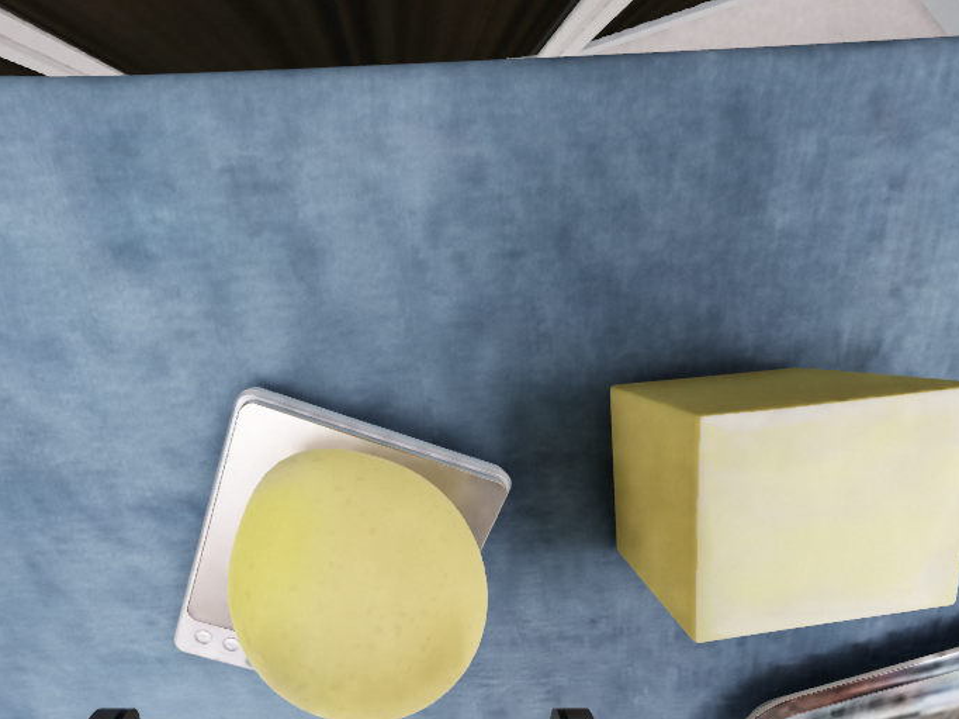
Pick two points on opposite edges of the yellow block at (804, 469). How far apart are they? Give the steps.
Actual span ≈ 8.0 cm
Opposite edges: (795, 367), (820, 624)
Span in pixels = √((820 - 795)² + (624 - 367)²) = 258 px
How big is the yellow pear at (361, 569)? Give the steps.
Actual span ≈ 6.9 cm
Opposite edges: (325, 718), (389, 461)
Span in pixels = √((389 - 325)² + (718 - 461)²) = 265 px
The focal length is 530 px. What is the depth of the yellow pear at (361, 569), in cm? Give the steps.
Distance from the camera = focal length × actual span / span in pixels = 530 × 6.9 / 265 = 13.8 cm
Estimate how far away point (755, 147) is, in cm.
16.9
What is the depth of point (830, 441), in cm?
13.3
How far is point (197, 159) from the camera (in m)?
0.170
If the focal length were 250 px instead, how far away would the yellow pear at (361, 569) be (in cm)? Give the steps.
Distance from the camera = focal length × actual span / span in pixels = 250 × 6.9 / 265 = 6.5 cm
